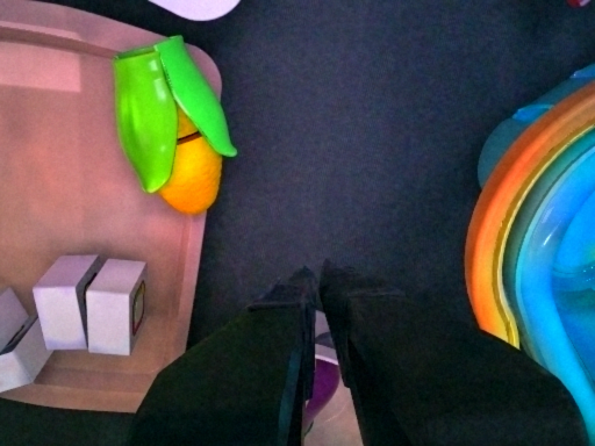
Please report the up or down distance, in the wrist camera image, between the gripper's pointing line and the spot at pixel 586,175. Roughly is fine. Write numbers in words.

Up two centimetres.

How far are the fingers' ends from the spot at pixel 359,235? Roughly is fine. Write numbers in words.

Sixteen centimetres.

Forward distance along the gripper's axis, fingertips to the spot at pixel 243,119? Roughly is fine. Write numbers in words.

Fifteen centimetres.

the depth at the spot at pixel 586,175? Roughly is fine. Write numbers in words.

Fifteen centimetres.

